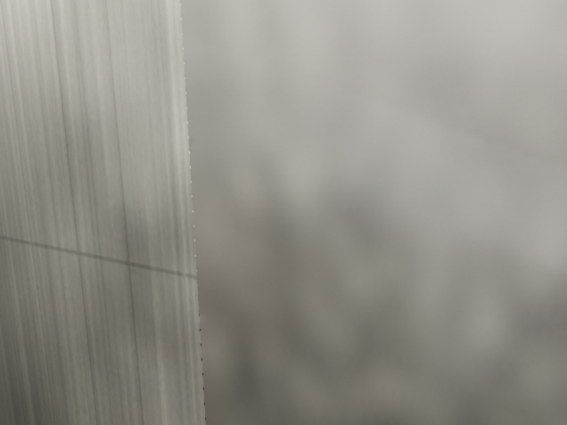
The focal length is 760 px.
Input: Please determine whether point (x=514, y=103) is closer to the camera than point (x=341, y=253). Answer yes or no.
Output: yes
Input: What's the depth to point (x=565, y=251) in meters?
Output: 1.08 metres
Input: Work out whether point (x=266, y=107) or point (x=121, y=177) is the more distant one.
Output: point (x=121, y=177)
Input: In this image, which is closer: point (x=396, y=402) or point (x=28, y=341)?
Output: point (x=396, y=402)
Input: Next, the distance between point (x=266, y=107) and point (x=396, y=402). In meters, please.
Output: 0.56 metres
